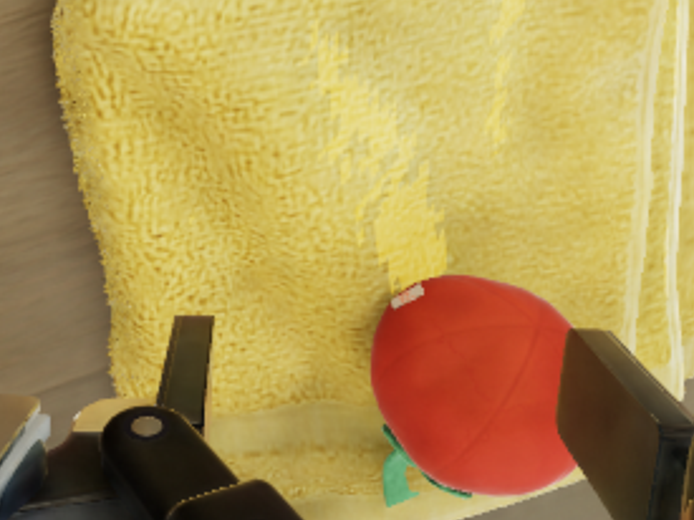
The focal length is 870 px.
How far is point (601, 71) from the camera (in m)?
0.221
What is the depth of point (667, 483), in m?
0.125
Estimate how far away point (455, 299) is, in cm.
20.2
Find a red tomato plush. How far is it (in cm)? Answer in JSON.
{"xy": [460, 352], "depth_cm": 19.1}
